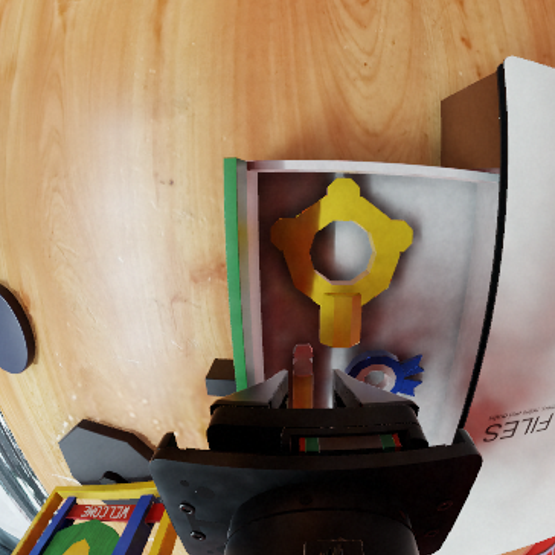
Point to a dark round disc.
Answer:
(2, 314)

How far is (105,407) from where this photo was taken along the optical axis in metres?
0.235

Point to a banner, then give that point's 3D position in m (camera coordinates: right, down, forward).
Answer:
(113, 510), at (-0.142, 0.195, 0.208)

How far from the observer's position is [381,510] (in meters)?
0.070

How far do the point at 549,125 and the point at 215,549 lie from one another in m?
0.198

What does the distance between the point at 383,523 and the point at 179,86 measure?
21.7 centimetres

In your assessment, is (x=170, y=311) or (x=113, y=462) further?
(x=113, y=462)

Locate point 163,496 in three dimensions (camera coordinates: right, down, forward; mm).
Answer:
(-38, 71, 87)

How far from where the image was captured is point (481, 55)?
142mm

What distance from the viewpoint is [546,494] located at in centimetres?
12.8

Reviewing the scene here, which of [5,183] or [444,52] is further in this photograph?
[5,183]

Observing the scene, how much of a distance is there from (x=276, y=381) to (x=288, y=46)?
17.7 centimetres

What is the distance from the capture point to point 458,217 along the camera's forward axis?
162mm

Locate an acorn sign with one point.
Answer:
[66,554]

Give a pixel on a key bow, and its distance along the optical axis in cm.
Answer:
(291,235), 16.0 cm

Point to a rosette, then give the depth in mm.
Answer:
(386, 363), 181 mm

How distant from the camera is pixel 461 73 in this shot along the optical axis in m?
0.147

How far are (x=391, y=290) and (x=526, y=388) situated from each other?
0.298 feet

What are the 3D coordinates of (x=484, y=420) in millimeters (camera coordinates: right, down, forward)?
(89, 63, 115)

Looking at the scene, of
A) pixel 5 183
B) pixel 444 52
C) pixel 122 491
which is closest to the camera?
pixel 444 52

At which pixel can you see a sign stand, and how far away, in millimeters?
(109, 462), 237 millimeters

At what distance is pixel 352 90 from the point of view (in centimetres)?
15.8

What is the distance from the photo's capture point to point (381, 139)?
165 millimetres
